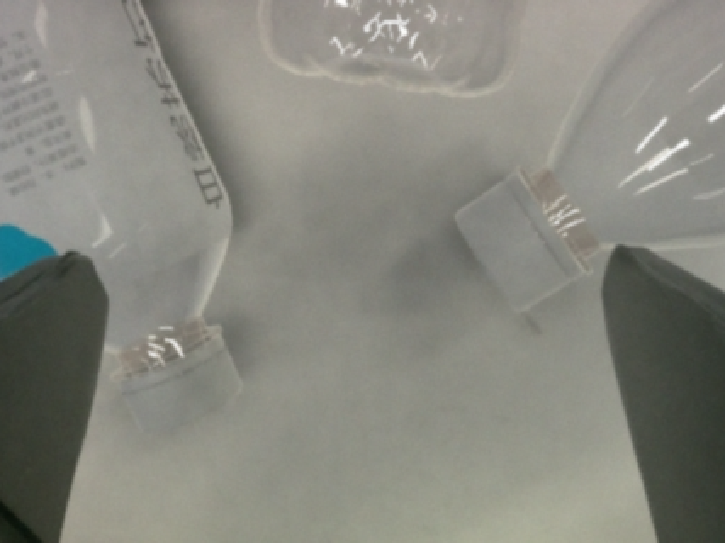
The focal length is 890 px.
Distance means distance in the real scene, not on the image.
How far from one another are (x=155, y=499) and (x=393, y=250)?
0.366 feet

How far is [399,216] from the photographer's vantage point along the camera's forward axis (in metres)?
0.260

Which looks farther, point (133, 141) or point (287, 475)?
point (287, 475)

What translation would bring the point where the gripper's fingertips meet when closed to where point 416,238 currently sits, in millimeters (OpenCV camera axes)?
(18, -5, 116)

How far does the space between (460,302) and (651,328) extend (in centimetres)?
13.4

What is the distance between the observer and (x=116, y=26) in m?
0.218

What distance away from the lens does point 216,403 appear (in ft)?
0.772

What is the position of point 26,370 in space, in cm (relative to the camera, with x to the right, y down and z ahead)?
(-4.6, 1.4, 12.3)

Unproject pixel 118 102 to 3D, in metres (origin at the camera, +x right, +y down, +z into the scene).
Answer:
(-0.058, -0.040, 0.213)

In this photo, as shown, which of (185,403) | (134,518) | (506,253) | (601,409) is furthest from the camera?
(134,518)

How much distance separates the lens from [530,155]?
0.830 ft

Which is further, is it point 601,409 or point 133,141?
point 601,409

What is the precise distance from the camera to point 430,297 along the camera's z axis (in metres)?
0.263

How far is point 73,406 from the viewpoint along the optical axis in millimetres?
139

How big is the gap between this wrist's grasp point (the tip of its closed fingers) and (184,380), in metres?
0.103

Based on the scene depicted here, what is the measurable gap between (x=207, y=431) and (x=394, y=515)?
0.064 metres

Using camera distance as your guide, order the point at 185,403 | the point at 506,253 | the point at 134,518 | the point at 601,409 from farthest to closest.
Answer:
the point at 134,518 → the point at 601,409 → the point at 185,403 → the point at 506,253

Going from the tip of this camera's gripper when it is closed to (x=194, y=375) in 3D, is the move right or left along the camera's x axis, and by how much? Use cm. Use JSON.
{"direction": "left", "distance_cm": 4.2}

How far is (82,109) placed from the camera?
0.682ft

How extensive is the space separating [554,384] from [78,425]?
15.9 centimetres

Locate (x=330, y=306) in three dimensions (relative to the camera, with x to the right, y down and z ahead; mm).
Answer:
(-10, 10, 267)

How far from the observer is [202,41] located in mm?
258

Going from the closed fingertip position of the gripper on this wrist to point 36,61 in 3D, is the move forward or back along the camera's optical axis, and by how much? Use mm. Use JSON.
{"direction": "forward", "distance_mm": 61}

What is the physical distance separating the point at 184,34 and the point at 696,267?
16.1 cm

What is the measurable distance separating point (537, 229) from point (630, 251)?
2.78 inches

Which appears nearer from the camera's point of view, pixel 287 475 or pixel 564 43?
pixel 564 43

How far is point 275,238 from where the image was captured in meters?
0.266
